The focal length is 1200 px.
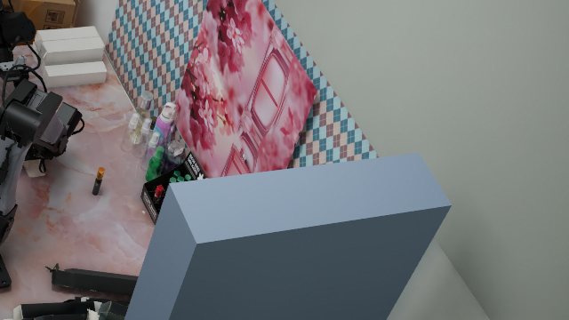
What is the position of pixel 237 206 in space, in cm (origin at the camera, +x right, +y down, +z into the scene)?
(-7.0, 7.0, 180.8)

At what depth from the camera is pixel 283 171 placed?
1.891m

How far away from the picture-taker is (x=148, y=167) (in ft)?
9.896

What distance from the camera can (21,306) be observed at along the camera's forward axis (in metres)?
2.654

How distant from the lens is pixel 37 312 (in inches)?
104.44

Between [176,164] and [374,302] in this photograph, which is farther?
[176,164]

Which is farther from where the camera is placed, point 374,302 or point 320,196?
point 374,302

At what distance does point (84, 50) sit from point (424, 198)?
59.92 inches

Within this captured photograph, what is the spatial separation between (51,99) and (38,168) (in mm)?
466

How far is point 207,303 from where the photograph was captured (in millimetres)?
1865

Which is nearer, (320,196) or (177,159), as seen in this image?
(320,196)

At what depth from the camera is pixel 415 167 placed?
6.529 feet

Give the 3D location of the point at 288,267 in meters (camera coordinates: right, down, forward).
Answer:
(0.006, 0.168, 1.884)

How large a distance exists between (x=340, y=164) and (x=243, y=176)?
0.178 m

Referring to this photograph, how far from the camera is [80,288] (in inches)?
107.27

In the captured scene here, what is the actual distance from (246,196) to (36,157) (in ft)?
3.981

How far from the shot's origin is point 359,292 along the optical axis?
2.040m
